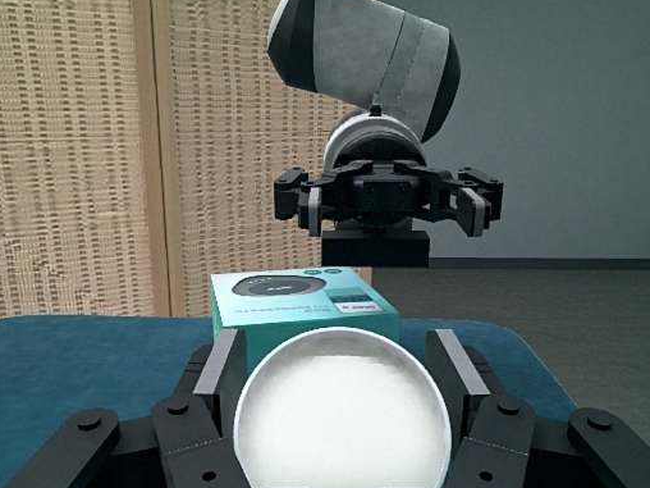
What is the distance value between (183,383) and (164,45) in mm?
966

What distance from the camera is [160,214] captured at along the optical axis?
1065 mm

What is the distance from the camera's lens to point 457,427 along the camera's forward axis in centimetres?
13.9

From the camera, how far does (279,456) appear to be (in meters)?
0.132

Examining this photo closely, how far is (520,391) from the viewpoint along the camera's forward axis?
557mm

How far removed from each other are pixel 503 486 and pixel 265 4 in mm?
1130

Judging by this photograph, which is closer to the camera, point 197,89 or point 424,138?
point 424,138

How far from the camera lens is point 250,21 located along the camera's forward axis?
1.079 meters

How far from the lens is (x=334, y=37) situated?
48.2 centimetres

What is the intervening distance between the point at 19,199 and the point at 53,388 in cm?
52.1

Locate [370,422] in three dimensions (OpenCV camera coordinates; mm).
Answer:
(11, 44, 137)

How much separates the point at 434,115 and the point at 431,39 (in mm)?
67

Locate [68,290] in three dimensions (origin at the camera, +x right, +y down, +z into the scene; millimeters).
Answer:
(-479, 86, 1028)

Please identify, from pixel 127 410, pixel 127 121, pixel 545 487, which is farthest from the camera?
pixel 127 121

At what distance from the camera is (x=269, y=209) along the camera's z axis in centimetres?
120.1

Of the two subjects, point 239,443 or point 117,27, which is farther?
point 117,27

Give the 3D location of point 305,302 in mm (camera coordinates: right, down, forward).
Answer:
(-19, 57, 533)

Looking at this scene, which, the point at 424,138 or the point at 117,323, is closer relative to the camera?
the point at 424,138

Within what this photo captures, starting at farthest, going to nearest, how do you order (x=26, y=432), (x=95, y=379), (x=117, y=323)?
(x=117, y=323)
(x=95, y=379)
(x=26, y=432)

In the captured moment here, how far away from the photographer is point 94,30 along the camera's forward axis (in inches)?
37.03

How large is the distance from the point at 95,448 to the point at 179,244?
102.1cm

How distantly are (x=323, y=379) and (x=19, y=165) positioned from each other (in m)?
0.971

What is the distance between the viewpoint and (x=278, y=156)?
1184mm
